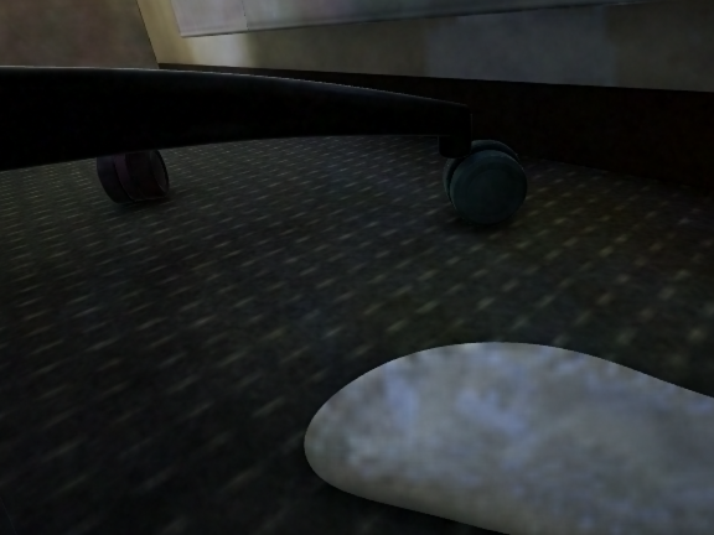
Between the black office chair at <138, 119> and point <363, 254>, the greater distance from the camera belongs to point <363, 254>.
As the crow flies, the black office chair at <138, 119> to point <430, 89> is 0.456 m.
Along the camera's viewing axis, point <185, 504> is 0.178 m out.
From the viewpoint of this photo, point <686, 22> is 0.333 m away.
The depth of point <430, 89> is 0.581 m.
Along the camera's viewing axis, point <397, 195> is 0.439 m out.
